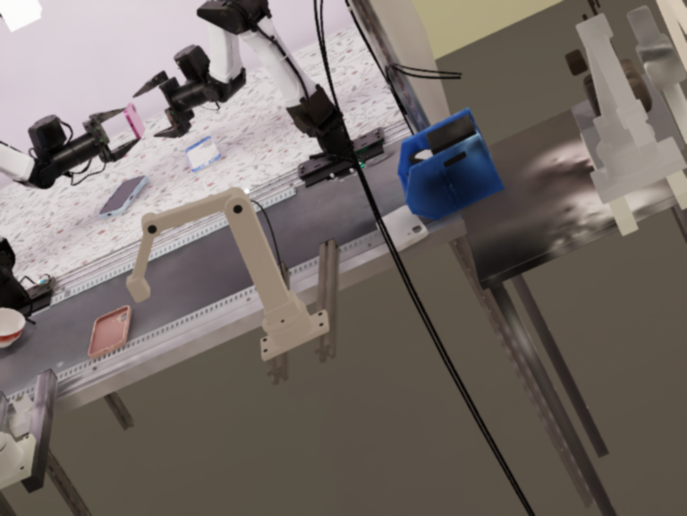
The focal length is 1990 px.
<question>distance camera the pink phone case at 104,327
A. 4.08 m
B. 7.13 m
C. 2.34 m</question>
<answer>A</answer>
<question>Depth estimate for the blue bin at 435,183, please.
A. 1.85 m
B. 3.77 m</question>
<answer>B</answer>
<question>Taking 10 m as the threshold, is point 117,305 beyond it from the camera?
A. Yes
B. No</question>
<answer>B</answer>
<question>Checking: how far is the magenta phone at 131,113 from my camera right now?
A. 9.75 m
B. 4.48 m</question>
<answer>B</answer>
